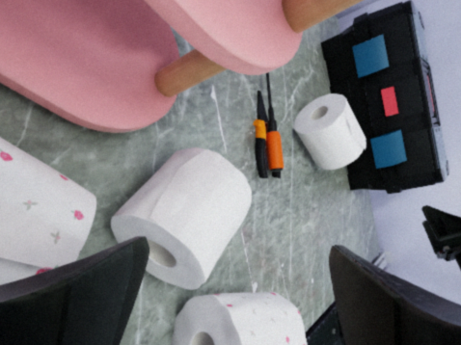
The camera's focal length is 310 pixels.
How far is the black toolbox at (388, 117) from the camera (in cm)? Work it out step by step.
True size: about 40.6 cm
Endpoints: (368, 13), (403, 189)
Size in pixels = sqrt((403 - 368)^2 + (189 - 13)^2) = 179 px
Depth = focal length * true size / size in pixels = 310 * 40.6 / 179 = 70.3 cm
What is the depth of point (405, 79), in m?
0.68
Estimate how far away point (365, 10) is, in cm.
88.4
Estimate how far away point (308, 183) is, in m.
0.63
